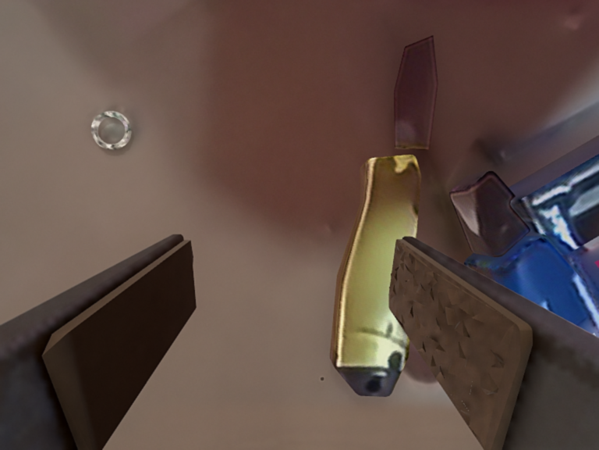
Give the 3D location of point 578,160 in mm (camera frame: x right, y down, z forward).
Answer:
(148, -34, 135)

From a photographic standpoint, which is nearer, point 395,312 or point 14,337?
point 14,337

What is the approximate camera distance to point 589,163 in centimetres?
12.9

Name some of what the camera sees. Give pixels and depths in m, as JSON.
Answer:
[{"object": "yellow utility knife", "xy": [390, 216], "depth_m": 0.142}, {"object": "small metal ring", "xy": [96, 120], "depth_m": 0.146}]

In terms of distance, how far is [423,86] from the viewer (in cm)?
14.8

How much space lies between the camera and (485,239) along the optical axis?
0.138m

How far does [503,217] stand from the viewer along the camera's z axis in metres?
0.134

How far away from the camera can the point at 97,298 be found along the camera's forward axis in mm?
46

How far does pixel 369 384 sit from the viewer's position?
144mm

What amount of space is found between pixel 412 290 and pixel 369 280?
0.071 m

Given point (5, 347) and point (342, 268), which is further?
point (342, 268)

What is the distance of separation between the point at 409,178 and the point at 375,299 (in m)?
0.070

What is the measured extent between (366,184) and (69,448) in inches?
5.52

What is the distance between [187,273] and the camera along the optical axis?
0.259 feet

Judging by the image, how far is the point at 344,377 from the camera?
0.475 ft

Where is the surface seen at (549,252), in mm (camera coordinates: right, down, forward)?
(126, 14, 128)

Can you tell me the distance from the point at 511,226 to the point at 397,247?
0.097 m

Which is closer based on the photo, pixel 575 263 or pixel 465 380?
pixel 465 380
